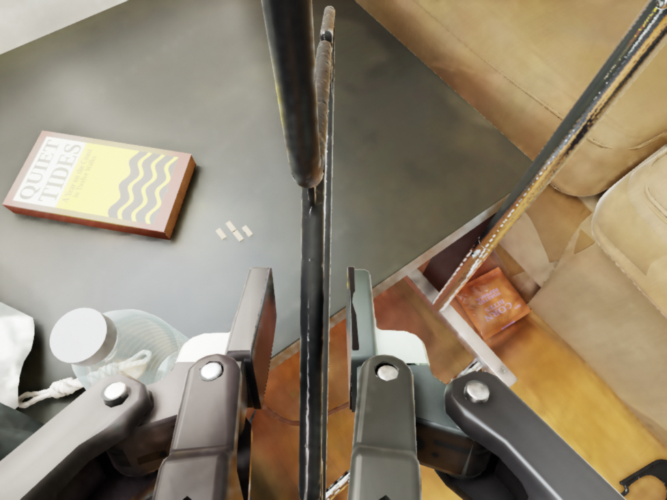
lateral correction for the yellow book near 131,194	Left
TCP to the clothes rack near 617,64 along tool axis	19.1 centimeters
fingertips → the spot at pixel 350,184	37.5 centimeters
the white cord near 56,390 left/right of gripper	Left
the clothes rack near 617,64 lateral offset from jaws	19.2 centimeters to the right
TCP-closest the spot at pixel 150,246 or the spot at pixel 321,128	The spot at pixel 321,128
the yellow book near 131,194 offset from the fingertips along pointing direction	32.0 centimeters
depth to the white cord near 56,390	39.3 centimeters
